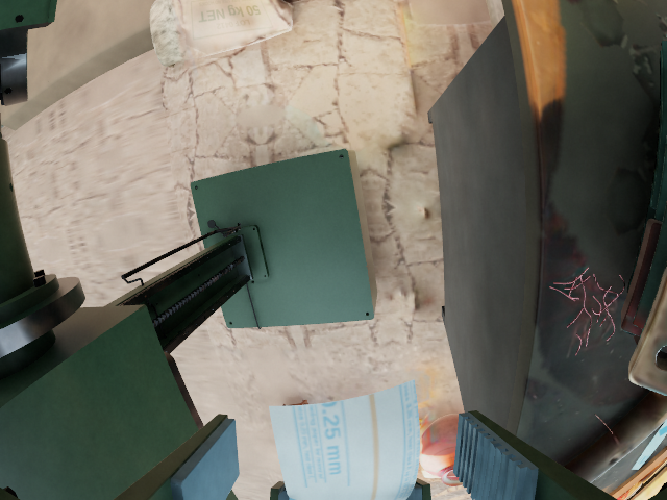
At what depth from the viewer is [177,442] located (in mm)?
258

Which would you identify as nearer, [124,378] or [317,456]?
[317,456]

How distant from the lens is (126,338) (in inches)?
9.05

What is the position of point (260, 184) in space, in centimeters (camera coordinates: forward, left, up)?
(97.0, 21.4, 19.0)

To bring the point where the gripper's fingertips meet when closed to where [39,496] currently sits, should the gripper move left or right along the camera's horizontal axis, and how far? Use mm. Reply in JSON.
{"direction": "left", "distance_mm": 184}

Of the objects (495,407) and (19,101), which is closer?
(19,101)

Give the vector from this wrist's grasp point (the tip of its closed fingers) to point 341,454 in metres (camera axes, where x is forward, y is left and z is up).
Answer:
(0.002, 0.003, -0.002)

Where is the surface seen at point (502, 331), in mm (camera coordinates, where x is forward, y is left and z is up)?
(421, -233, -112)

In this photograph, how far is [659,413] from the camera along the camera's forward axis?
0.188 metres

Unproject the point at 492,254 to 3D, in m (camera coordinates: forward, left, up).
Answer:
(0.464, -0.233, -0.007)

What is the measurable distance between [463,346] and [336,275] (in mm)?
421

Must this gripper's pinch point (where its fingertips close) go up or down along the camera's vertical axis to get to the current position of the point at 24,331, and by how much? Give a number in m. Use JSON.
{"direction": "up", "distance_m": 0.020}

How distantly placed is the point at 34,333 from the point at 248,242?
87.0 cm

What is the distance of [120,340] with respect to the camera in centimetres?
22.3

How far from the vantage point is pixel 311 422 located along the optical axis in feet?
0.331

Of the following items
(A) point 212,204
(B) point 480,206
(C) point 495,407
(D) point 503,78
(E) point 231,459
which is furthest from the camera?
(A) point 212,204

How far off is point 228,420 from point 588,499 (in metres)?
0.103

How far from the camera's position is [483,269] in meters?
0.531

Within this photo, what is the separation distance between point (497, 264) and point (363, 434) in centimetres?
40.2

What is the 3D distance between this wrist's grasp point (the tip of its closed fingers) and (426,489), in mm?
47

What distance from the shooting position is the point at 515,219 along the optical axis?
34.8 cm

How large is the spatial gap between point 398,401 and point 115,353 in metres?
0.218

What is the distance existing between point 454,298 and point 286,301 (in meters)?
0.511

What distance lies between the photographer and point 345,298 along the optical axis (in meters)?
1.020

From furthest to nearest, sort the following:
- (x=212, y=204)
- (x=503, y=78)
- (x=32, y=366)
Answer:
(x=212, y=204), (x=503, y=78), (x=32, y=366)

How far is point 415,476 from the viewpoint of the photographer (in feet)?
0.370

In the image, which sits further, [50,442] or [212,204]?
[212,204]
